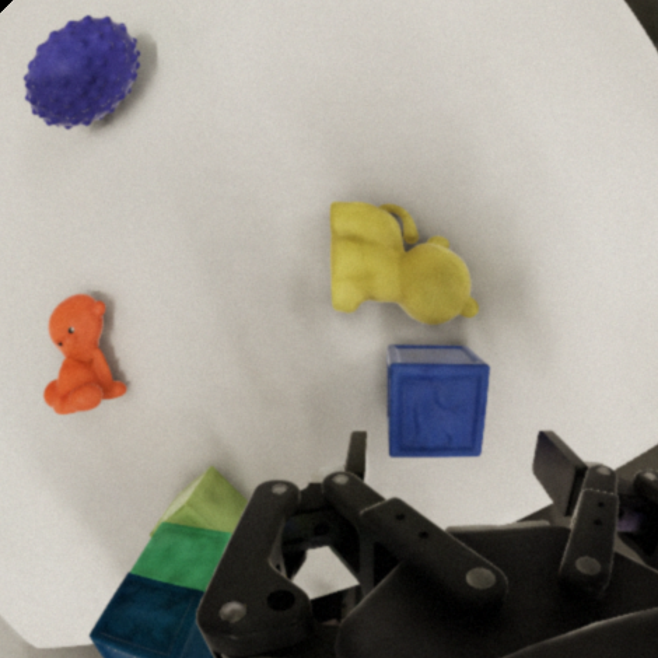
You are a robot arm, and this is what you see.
Q1. Does the yellow toy at column 371, row 262 lie beyond 50 centimeters of the camera? Yes or no?
A1. no

Q2. Find the depth of the orange-red toy at column 81, row 374. Answer in cm.
A2. 23.7 centimeters

Q3. From the camera's point of view, is the purple ball at column 84, row 102 or the dark blue block at column 177, row 657 farther away?
A3. the purple ball

